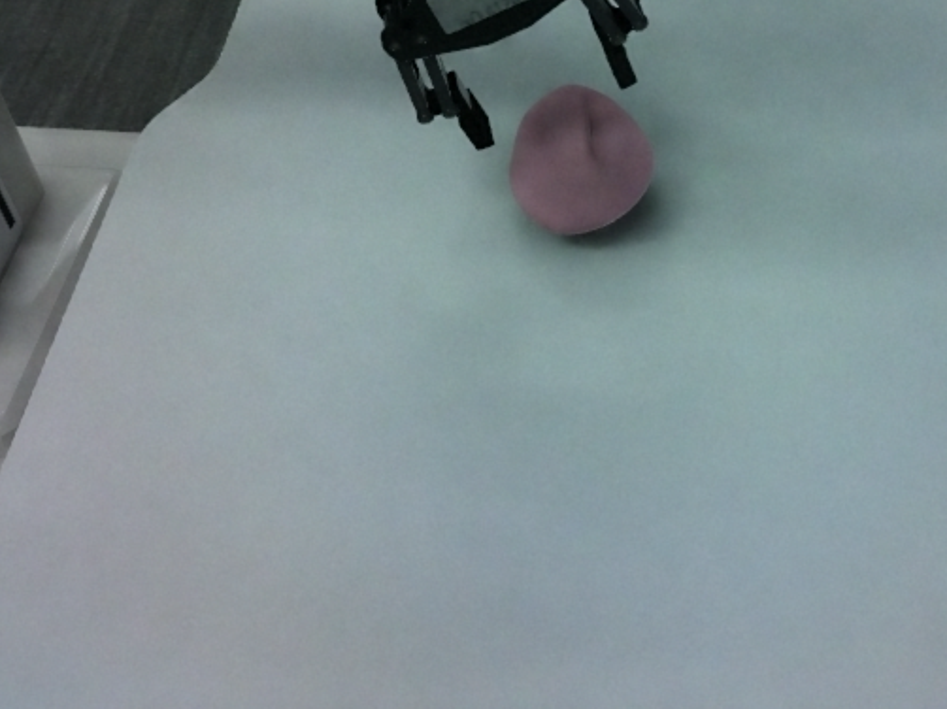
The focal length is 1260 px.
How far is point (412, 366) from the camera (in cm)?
51.5
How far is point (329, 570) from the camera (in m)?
0.454
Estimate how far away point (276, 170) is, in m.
0.588
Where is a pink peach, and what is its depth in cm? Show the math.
Position in the image: (602, 174)
Opposite edges: (524, 214), (626, 113)
Size in the image = sqrt((626 - 524)**2 + (214 - 113)**2) = 144 px
Actual size ~ 6.5 cm
Distance = focal length * actual size / size in the image = 1260 * 6.5 / 144 = 56.9 cm
